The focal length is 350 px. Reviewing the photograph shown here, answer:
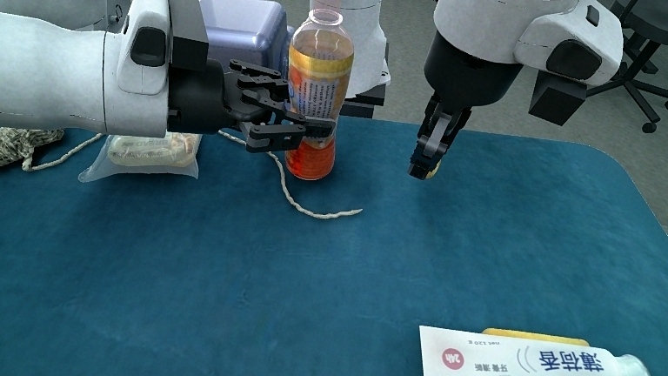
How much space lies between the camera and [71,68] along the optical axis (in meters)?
0.26

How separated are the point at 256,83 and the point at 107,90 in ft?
0.46

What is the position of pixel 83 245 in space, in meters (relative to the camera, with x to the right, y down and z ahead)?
(-0.281, 0.065, 0.388)

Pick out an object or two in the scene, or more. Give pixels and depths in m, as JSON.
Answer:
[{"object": "rope cord", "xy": [283, 187], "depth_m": 0.456}, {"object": "drink bottle", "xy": [317, 64], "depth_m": 0.330}]

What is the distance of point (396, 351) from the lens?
0.34 m

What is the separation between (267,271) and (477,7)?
12.23 inches

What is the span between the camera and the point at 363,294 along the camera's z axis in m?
0.37

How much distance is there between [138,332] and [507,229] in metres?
0.43

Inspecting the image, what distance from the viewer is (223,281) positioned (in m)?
0.37

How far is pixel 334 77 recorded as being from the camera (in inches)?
13.52

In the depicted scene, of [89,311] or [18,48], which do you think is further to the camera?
[89,311]

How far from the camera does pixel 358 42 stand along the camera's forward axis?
1.759ft

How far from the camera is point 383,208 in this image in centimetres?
45.1

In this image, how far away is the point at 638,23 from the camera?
163.9 centimetres

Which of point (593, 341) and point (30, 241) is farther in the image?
point (30, 241)

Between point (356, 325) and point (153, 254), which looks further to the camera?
point (153, 254)

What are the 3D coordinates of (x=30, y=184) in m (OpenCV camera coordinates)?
(-0.384, -0.004, 0.439)

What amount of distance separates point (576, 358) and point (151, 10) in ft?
1.43
